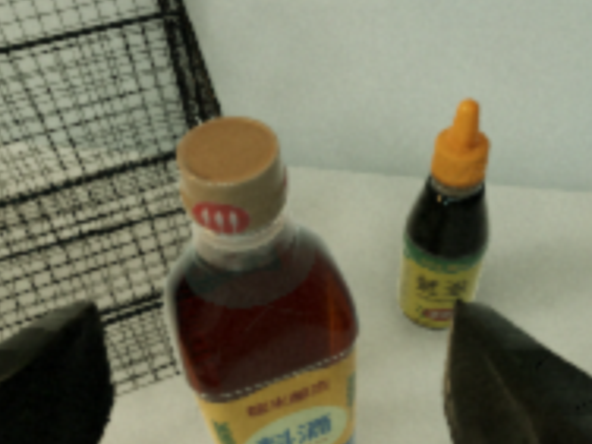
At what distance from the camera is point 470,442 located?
0.303 ft

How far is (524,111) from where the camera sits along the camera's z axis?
1.586 feet

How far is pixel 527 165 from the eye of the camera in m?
0.519

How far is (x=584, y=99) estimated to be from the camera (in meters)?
0.465

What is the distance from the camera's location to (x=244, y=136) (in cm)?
19.8

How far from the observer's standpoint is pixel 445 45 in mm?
458

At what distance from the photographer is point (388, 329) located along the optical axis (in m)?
0.447
